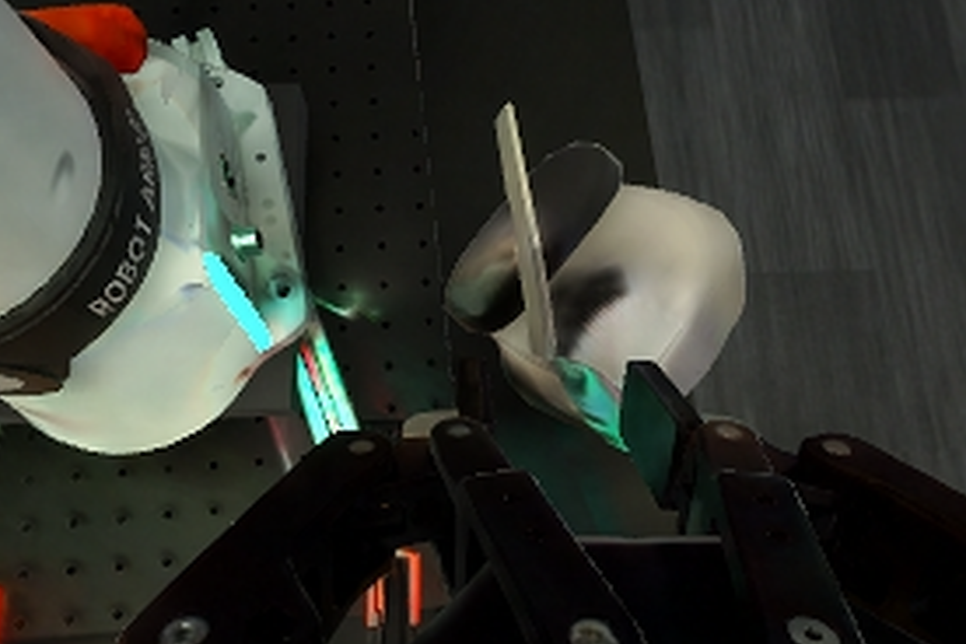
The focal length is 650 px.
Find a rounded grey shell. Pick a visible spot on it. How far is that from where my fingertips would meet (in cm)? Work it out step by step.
Where the fingertips would meet: at (554, 392), depth ≈ 17.3 cm
Rounded grey shell: at (572, 299), depth ≈ 25.9 cm
Forward = object depth − fingertip depth = 25.9 − 17.3 = 8.6 cm
Right of the fingertips ≈ 1.9 cm
Down from the fingertips ≈ -3.6 cm
Distance = √(forward² + right² + down²) = √(8.6² + 1.9² + (-3.6)²) = 9.5 cm
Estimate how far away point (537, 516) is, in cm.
9.3
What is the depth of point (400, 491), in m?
0.119
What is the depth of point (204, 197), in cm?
27.9
